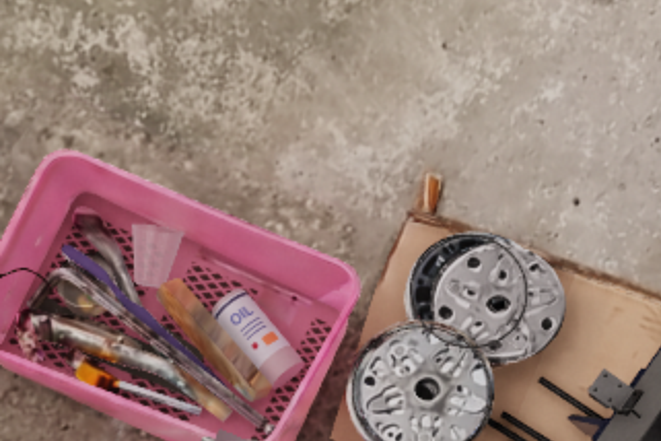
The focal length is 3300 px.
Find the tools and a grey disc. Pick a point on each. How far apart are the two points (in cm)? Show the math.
Tools: at (48, 330), depth ≈ 310.9 cm
Grey disc: at (480, 273), depth ≈ 312.2 cm
Offset across the image ≈ 41.0 cm
Depth offset = 312.2 - 310.9 = 1.3 cm
Total distance = √(offset across the image² + depth offset²) = √(41.0² + 1.3²) = 41.0 cm
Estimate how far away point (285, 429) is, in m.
3.031
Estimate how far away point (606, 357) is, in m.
3.147
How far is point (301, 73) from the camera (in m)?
3.233
